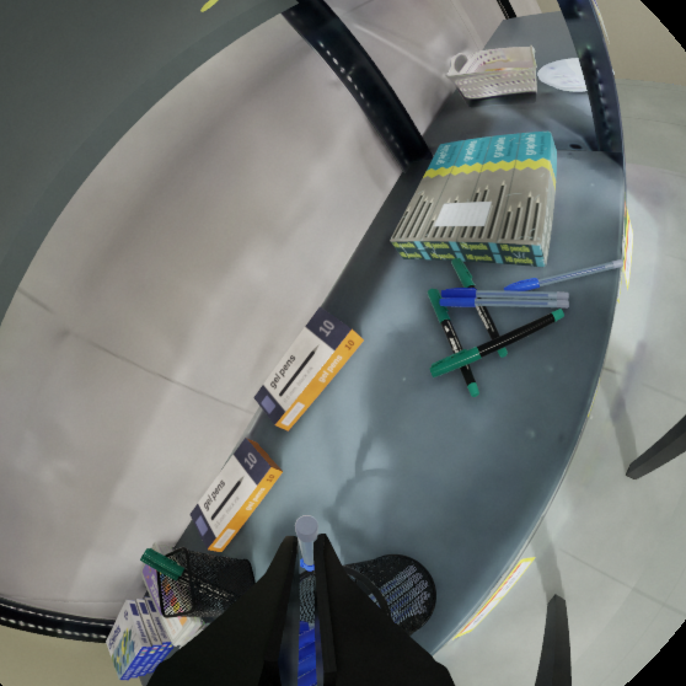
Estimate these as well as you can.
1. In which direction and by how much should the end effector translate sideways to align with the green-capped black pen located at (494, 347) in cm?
Looks like 16.7 cm right.
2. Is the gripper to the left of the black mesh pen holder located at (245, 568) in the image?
no
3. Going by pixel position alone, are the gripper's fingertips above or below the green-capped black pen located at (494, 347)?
The gripper's fingertips appear below the green-capped black pen located at (494, 347) in the photo.
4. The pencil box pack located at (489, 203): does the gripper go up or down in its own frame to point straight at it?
You'd move up.
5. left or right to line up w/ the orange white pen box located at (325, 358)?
Right, I think.
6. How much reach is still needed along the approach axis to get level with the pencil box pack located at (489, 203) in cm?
Roughly 19.5 cm ahead of the tips.
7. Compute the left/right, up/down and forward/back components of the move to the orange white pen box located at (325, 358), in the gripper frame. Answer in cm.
The gripper should go 1.6 cm right, 8.4 cm up and 28.3 cm forward.
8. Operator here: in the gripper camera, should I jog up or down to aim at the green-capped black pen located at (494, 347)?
Up, in its own frame.
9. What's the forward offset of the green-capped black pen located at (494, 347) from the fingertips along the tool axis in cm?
15.1 cm.
